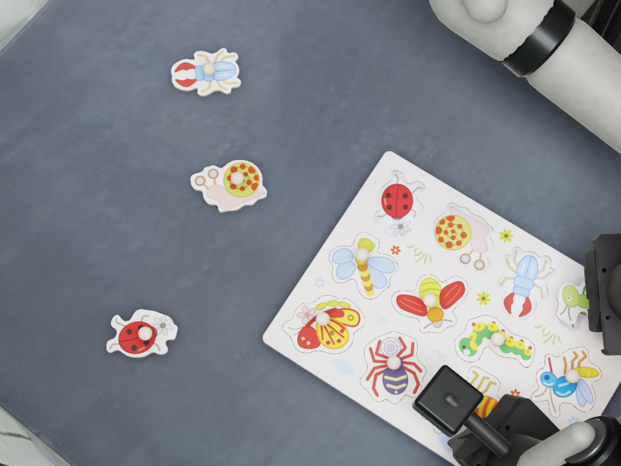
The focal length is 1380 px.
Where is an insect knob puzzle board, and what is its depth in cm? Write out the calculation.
Pixel: (494, 264)
Edges: (397, 429), (524, 231)
Span in the image = √((524 − 397)² + (429 − 231)²) = 235 px
Actual span ≈ 22.1 cm
Distance from the camera = focal length × actual span ÷ span in the image = 1380 × 22.1 ÷ 235 = 129.8 cm
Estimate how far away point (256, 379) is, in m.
1.253
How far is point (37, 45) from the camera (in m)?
1.355
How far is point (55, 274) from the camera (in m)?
1.281
